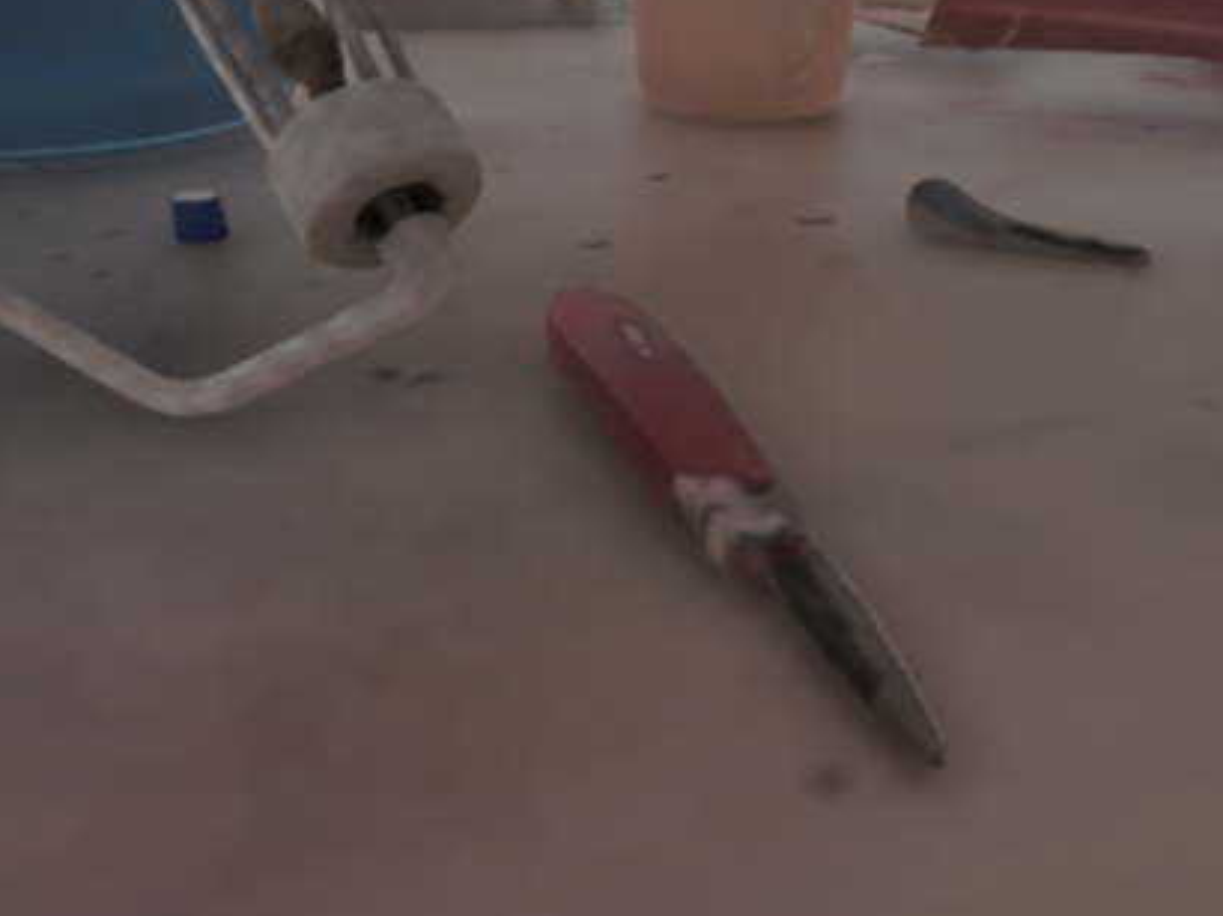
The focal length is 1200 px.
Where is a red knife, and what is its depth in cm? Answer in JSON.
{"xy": [762, 544], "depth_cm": 25.5}
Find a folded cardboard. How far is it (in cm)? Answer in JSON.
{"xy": [1003, 10], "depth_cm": 70.9}
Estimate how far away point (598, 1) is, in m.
1.067
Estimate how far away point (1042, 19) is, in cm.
70.6
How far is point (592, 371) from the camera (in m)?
0.319
